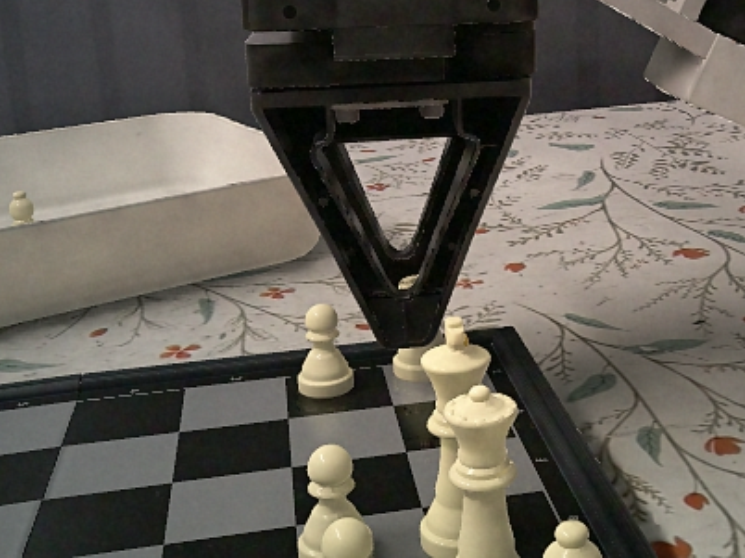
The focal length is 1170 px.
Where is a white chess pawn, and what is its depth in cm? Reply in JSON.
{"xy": [328, 362], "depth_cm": 31.5}
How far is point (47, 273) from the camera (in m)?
0.433
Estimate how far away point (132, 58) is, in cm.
79.4
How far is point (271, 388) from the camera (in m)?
0.322
